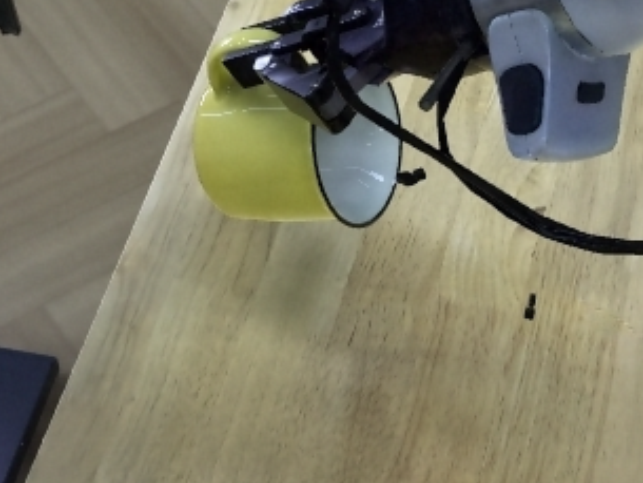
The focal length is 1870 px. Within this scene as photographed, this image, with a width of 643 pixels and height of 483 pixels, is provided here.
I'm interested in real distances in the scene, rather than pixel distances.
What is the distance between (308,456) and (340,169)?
0.549ft

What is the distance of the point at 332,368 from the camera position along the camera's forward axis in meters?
1.053

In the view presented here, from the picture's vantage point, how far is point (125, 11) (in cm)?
228.4

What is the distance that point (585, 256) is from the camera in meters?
1.096

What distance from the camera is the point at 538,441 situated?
3.327 ft

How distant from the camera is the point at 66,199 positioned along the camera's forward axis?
2.088 m

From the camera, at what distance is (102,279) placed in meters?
2.009

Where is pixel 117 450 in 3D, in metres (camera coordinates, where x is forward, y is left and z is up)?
(1.025, 0.113, -0.115)

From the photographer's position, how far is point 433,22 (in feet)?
2.878

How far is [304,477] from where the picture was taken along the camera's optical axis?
1.007 meters

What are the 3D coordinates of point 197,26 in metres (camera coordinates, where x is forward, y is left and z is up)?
(2.259, 0.151, 0.260)

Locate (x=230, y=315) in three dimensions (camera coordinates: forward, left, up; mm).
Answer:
(1082, 53, -43)

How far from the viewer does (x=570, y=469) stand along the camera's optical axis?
1002 millimetres

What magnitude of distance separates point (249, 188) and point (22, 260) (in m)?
1.061
